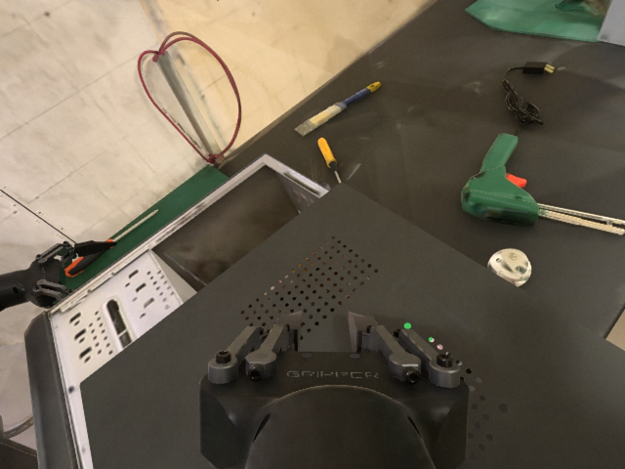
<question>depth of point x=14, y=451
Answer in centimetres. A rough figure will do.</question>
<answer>Roughly 40 centimetres from the viewpoint.</answer>
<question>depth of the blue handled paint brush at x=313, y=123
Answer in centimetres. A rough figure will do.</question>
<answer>Roughly 77 centimetres from the viewpoint.</answer>
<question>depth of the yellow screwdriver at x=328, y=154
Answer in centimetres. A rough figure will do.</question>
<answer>Roughly 67 centimetres from the viewpoint.</answer>
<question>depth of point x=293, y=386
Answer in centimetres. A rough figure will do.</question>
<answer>Roughly 11 centimetres from the viewpoint.</answer>
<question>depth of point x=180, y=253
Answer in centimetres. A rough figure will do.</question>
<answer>Roughly 46 centimetres from the viewpoint.</answer>
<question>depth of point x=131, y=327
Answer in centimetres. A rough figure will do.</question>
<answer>Roughly 34 centimetres from the viewpoint.</answer>
